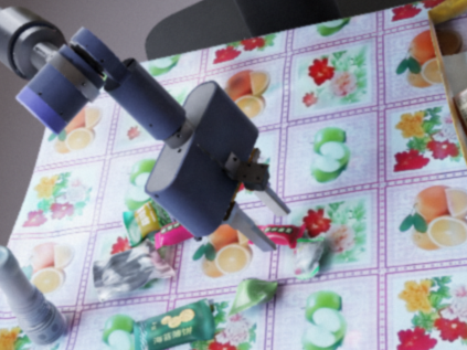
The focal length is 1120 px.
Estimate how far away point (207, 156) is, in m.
1.221
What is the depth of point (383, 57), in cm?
144.1
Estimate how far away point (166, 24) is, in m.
2.259
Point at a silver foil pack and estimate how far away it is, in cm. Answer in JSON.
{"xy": [120, 278], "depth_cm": 135.7}
